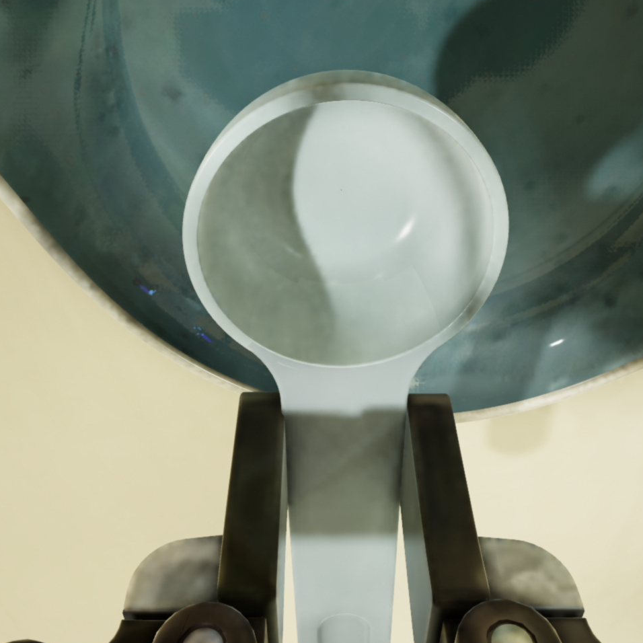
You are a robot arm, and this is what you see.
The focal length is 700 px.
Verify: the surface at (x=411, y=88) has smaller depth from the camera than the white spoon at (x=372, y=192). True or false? true
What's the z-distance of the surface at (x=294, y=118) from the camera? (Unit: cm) 10.0cm from the camera.
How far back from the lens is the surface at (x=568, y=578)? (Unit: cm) I'd estimate 8.9cm.
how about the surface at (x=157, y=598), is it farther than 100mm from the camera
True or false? false
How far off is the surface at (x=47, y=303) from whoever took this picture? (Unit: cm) 20.7cm or so.
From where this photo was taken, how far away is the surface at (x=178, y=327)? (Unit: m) 0.176m from the camera.
